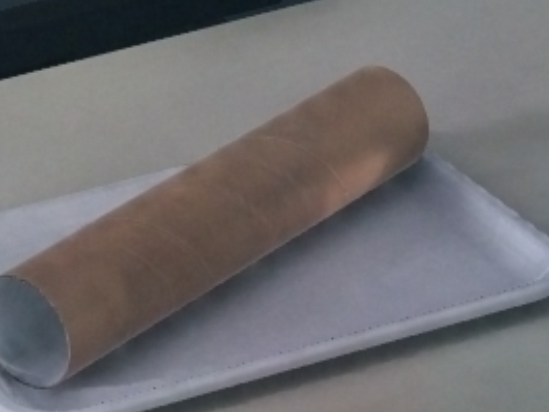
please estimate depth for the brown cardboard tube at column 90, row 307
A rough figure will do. approximately 1.4m
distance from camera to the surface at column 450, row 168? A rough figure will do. approximately 1.5m
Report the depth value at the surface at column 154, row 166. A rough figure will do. approximately 1.6m
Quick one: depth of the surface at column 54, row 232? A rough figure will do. approximately 1.5m
